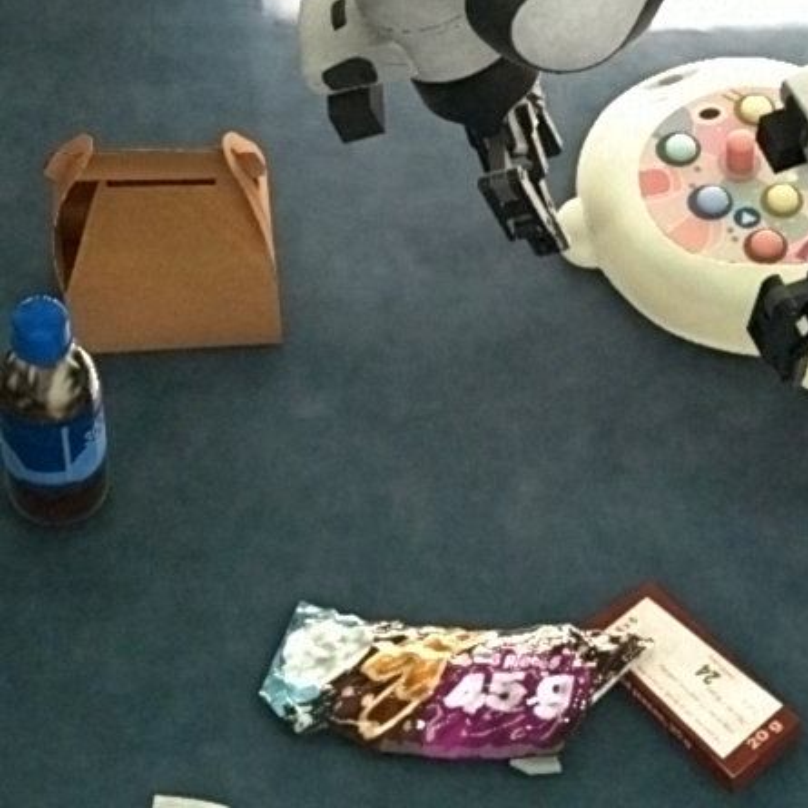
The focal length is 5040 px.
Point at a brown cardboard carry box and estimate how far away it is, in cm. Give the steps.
Position in the image: (142, 226)
Edges: (52, 249), (272, 231)
Size in the image = √((272 - 52)² + (249 - 231)²) = 221 px
Physical size ≈ 12.9 cm
Depth = focal length × physical size / size in the image = 5040 × 12.9 / 221 = 294.2 cm
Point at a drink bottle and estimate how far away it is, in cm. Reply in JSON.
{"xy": [48, 487], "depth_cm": 279.5}
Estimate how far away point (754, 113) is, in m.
2.98
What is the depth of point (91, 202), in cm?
294.3
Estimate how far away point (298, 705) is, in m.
2.75
